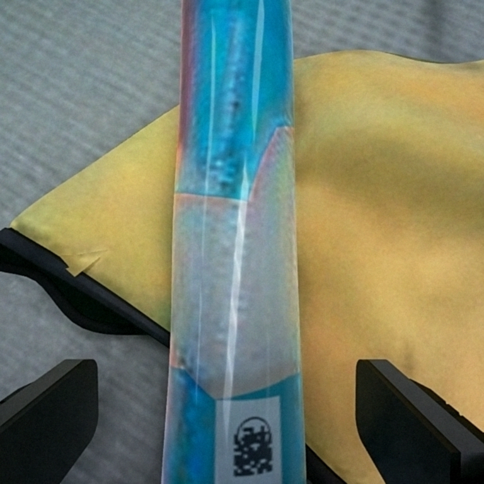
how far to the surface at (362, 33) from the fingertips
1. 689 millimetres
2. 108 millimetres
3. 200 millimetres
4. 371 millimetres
3.
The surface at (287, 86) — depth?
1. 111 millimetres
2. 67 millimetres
1.
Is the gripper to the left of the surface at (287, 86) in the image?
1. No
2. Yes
2.
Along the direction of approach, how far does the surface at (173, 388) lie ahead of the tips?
7 millimetres
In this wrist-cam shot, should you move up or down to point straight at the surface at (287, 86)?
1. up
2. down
1.
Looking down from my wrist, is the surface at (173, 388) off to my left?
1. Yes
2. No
1.
